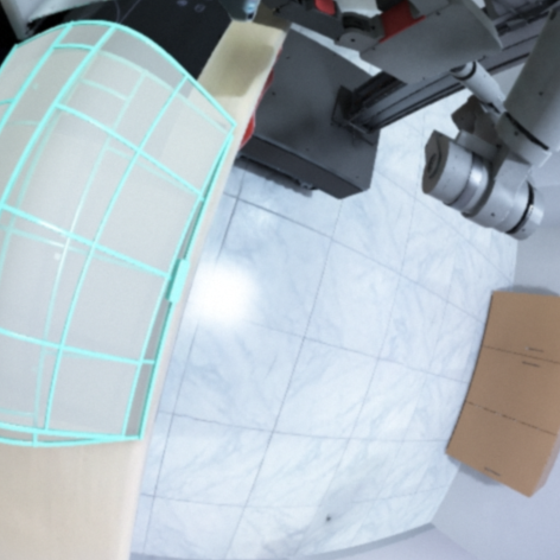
[request] Estimate the extra distance from the camera to the point at (347, 90) compared with the point at (215, 43). Answer in centimetres.
[reply] 67.4 cm
[request] What is the direct line distance between the point at (285, 299) and the point at (347, 90) in centimetres?
[reply] 88.3 cm
[request] What's the as-the-crow-flies distance from the point at (160, 430) to the teal gridded panel at (84, 112) in centimetres?
[reply] 126.8 cm
[request] In three-dimensional space, how far apart are the point at (215, 43) and the point at (407, 57) in centimetres?
[reply] 25.3 cm
[request] What is the Euclidean distance between the point at (163, 472) and the point at (0, 457) in centimetres?
[reply] 117.2 cm
